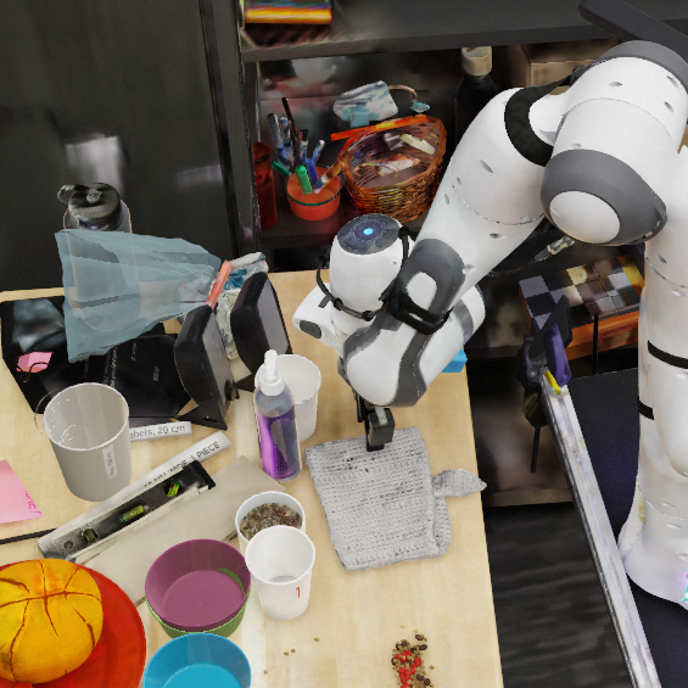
the orange pumpkin near <49, 597> z-depth: 2.33 meters
the wicker basket near <378, 175> distance from the pump bottle near <277, 454>: 0.79 meters
the black speaker near <214, 398> distance from the pink sticky note near <3, 484>: 0.27 meters
which nearer the black speaker near <214, 398> vs the wicker basket near <378, 175>: the black speaker
